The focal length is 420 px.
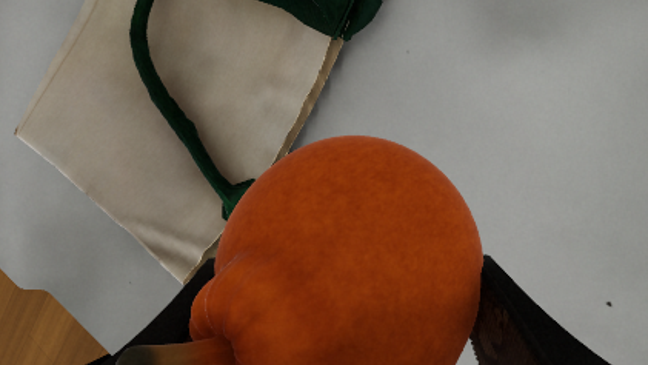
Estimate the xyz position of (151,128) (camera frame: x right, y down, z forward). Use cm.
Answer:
(-14.4, -4.5, 35.9)

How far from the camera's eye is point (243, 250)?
0.352ft

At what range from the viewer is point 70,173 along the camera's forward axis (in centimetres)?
35.4

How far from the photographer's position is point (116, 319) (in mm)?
426

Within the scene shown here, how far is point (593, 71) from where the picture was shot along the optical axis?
0.257 m

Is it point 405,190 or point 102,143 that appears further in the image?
point 102,143

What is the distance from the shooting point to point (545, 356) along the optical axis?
3.48 inches

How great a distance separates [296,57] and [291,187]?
22.2 centimetres

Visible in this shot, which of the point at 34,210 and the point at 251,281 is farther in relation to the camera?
the point at 34,210

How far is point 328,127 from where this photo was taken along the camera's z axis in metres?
0.329

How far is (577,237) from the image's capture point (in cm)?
26.3

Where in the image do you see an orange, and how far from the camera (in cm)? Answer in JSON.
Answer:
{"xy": [351, 293], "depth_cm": 9.4}

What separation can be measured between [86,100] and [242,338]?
1.194 ft

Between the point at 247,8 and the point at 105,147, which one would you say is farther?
the point at 105,147

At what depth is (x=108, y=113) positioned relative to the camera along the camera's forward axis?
37.2cm

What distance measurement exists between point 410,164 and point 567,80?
20.4 cm

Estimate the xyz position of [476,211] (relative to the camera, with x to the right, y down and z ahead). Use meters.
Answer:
(0.104, 0.020, 0.287)

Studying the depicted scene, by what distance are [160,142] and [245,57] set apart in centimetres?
9.9
